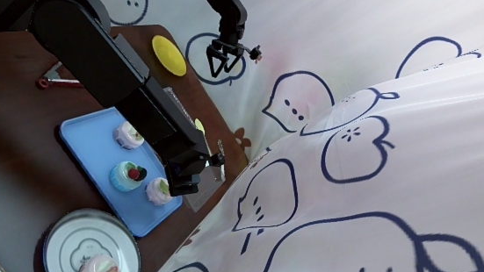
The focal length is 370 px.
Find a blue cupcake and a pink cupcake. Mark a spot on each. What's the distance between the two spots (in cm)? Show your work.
Blue cupcake: at (123, 179), depth ≈ 85.7 cm
Pink cupcake: at (161, 196), depth ≈ 93.6 cm
Difference in the image plane ≈ 7.4 cm
Depth difference = 93.6 − 85.7 = 7.9 cm
Distance = √(difference in the image plane² + depth difference²) = √(7.4² + 7.9²) = 10.8 cm
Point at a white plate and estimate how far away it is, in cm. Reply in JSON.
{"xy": [71, 248], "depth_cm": 72.0}
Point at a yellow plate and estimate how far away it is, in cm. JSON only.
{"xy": [175, 62], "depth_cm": 130.4}
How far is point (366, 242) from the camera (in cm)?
50.1
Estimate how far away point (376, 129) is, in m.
0.703
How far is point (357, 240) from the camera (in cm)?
51.3
